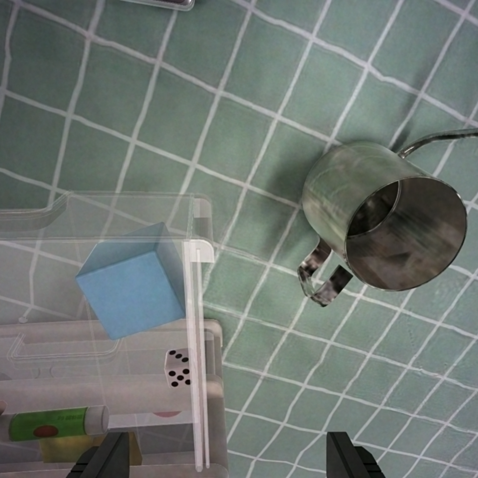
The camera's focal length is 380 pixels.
| distance from fingertips to the surface at (364, 246) | 16.4 cm |
| fingertips to the metal pitcher near (383, 237) | 17.4 cm |
| remaining stroke from the jaw tips to the surface at (399, 209) | 11.6 cm |
| pre-approach fingertip alignment for the surface at (334, 222) | 5.5 cm right, then 9.1 cm up |
